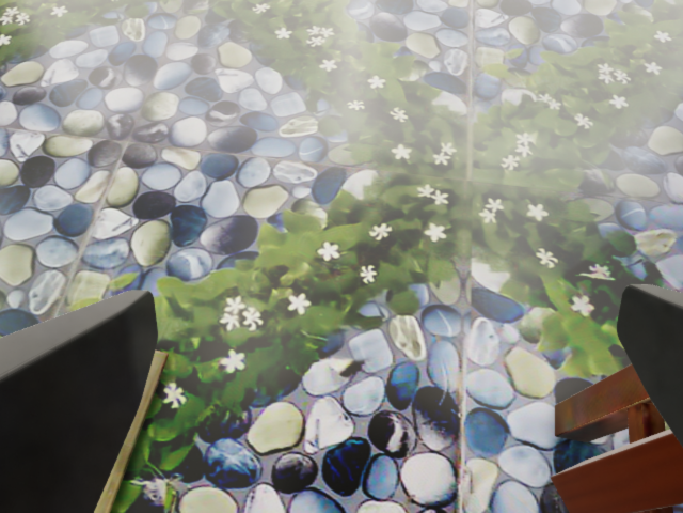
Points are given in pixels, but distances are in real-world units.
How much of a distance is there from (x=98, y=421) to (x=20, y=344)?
1.7 centimetres

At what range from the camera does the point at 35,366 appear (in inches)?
2.75

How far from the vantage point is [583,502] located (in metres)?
0.359

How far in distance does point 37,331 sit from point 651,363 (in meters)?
0.097

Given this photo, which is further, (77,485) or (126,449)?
(126,449)

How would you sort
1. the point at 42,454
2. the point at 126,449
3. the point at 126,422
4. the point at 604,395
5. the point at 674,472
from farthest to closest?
1. the point at 126,449
2. the point at 604,395
3. the point at 674,472
4. the point at 126,422
5. the point at 42,454

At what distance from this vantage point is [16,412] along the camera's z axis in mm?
67

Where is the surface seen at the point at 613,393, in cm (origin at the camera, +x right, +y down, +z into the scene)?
(19.8, 10.0, 43.2)

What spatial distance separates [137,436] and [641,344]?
1.610ft

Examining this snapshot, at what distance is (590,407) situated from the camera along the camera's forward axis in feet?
1.524

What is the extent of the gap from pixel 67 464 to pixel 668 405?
0.302 feet

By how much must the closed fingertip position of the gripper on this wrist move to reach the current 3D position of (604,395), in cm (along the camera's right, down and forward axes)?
(18.8, 9.3, 33.4)

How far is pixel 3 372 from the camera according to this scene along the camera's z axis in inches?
2.56

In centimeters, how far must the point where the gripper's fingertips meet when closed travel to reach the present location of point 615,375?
38.3

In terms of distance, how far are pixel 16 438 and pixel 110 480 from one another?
0.483 meters

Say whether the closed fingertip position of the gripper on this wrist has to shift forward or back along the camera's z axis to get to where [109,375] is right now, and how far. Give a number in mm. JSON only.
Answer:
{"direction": "back", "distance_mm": 23}

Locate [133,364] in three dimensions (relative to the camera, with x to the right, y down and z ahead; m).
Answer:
(-0.034, 0.018, 0.096)

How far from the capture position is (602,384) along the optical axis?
1.484 ft

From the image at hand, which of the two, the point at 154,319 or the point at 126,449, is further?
the point at 126,449

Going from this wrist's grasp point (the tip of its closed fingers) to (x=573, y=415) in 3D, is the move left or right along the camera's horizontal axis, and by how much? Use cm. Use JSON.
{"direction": "right", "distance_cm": 18.4}

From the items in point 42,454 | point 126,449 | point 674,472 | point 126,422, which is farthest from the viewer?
point 126,449

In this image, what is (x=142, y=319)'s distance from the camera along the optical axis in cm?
10.1

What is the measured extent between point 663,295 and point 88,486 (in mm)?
95

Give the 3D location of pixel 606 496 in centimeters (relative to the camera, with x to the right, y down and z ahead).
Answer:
(14.9, 13.5, 33.4)

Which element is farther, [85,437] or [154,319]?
[154,319]

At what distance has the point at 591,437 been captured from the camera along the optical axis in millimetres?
504

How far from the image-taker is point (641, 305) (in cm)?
10.4
